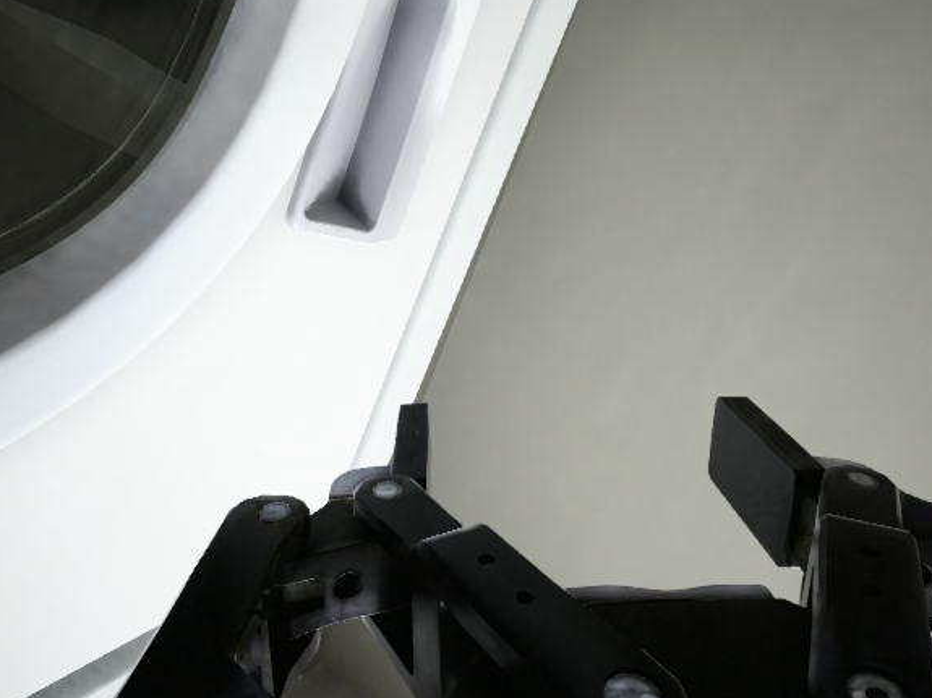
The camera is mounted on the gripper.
Could you work out how far sideways the hand needs to shift to line up with the point at (461, 39)? 22 mm left
In the wrist view, how should the gripper be shifted to sit in line with the point at (239, 452)? 105 mm left and 48 mm down
What side-to-side motion aligns the claw with the point at (49, 676)? 159 mm left
Is the point at (239, 452) still farther away than 100 mm along the line the tool tip is pointing? Yes or no? no
Tell me how much farther the gripper must advance to line up with the point at (49, 676). 25 mm
Along the direction of approach, how far does the point at (461, 39) lie ahead of the tips? 115 mm
Determine the vertical component, in the gripper camera image, of the point at (49, 676)'s offset from the gripper's pointing line. 102 mm down
